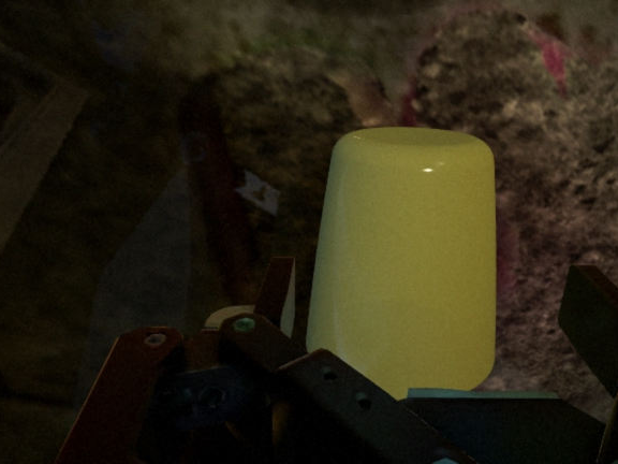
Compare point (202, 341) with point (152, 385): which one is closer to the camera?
point (152, 385)
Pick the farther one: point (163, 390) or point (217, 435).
point (217, 435)
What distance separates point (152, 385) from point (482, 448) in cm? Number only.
6
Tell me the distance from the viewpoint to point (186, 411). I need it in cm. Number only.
11
